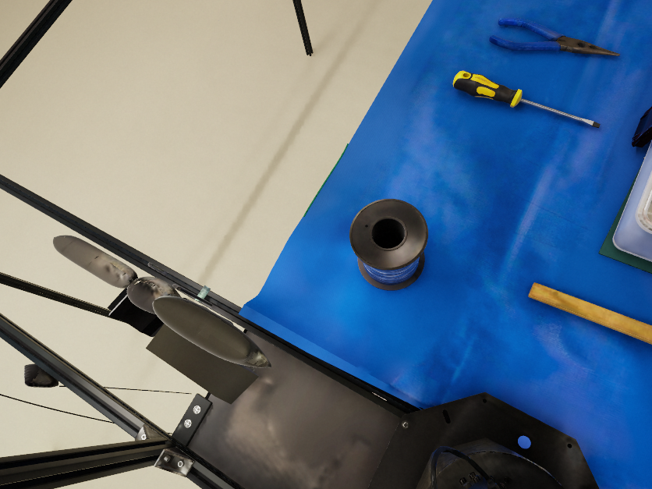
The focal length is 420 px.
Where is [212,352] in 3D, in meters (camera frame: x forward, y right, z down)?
(0.277, -0.078, 0.074)

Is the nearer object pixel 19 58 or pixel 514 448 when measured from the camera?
pixel 514 448

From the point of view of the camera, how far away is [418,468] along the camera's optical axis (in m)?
0.403

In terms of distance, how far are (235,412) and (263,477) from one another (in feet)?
0.251

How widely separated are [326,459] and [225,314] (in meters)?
0.202

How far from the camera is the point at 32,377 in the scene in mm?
494

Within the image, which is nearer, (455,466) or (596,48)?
(455,466)

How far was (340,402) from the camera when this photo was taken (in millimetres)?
468

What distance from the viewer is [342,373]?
0.465 meters

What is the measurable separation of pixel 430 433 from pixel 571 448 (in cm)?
12.5

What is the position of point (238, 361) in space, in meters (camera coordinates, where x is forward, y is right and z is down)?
(0.271, -0.059, 0.078)

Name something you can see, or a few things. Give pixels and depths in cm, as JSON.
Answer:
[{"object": "blue-handled needle-nose pliers", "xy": [568, 43], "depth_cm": 58.0}]

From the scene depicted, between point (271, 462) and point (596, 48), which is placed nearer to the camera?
point (271, 462)

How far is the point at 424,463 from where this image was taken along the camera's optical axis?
404mm

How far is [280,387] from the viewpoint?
0.484 metres

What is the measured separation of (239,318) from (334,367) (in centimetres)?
13.1

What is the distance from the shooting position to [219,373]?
11.56 inches

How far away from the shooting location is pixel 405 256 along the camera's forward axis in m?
0.428
